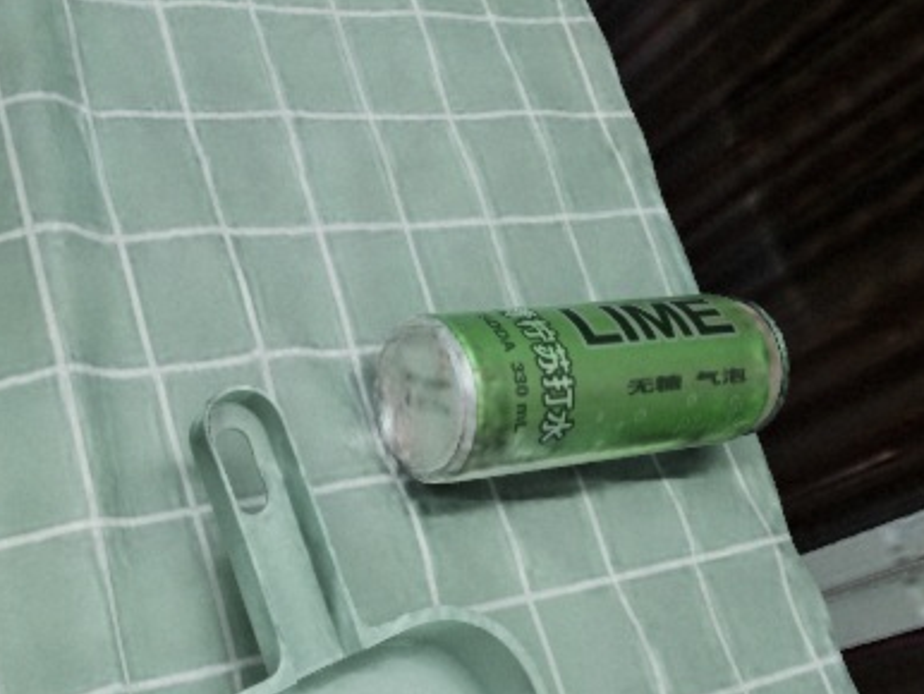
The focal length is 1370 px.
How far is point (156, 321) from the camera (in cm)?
44.4
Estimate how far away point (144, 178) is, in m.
0.465
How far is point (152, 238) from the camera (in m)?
0.456
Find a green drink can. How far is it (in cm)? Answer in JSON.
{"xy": [645, 393], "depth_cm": 45.4}
